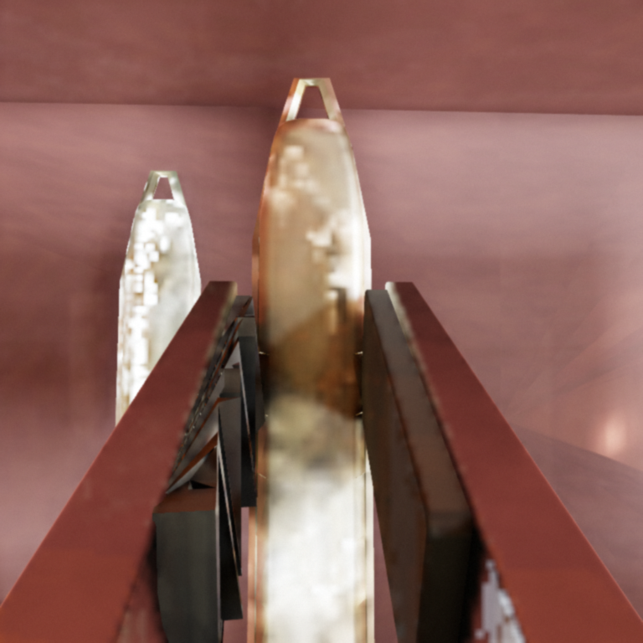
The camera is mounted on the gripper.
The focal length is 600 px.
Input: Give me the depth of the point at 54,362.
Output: Close to 13.7cm.
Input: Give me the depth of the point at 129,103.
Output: Close to 14.0cm.
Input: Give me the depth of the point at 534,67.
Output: Close to 12.2cm.
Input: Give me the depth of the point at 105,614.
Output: Close to 3.2cm.
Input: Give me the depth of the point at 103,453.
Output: Close to 4.5cm.
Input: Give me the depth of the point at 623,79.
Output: Close to 12.7cm.
